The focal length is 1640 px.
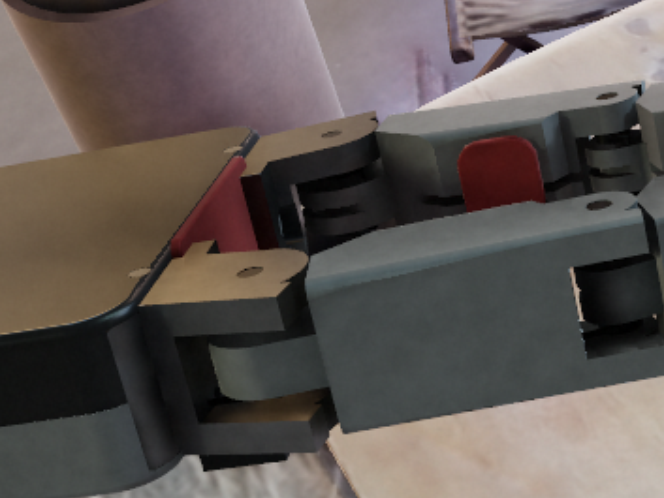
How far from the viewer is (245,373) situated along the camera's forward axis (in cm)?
35.4

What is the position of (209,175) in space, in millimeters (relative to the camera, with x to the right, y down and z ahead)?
(-32, -19, 432)

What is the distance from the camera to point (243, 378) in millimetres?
355

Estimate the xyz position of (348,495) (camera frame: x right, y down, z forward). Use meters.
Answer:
(0.007, 0.103, 0.684)

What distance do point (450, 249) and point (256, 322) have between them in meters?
0.044

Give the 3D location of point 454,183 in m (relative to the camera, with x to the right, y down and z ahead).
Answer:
(0.032, -0.017, 0.430)

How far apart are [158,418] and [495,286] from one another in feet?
0.263

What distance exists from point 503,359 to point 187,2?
0.540 meters

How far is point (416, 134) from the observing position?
0.432m

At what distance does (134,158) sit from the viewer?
467mm

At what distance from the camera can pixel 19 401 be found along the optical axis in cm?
35.6

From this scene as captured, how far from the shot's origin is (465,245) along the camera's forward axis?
343mm

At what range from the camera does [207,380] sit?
367 millimetres

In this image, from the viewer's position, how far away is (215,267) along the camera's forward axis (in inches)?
14.46

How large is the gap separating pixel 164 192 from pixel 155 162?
0.033 meters

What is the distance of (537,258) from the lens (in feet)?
1.111
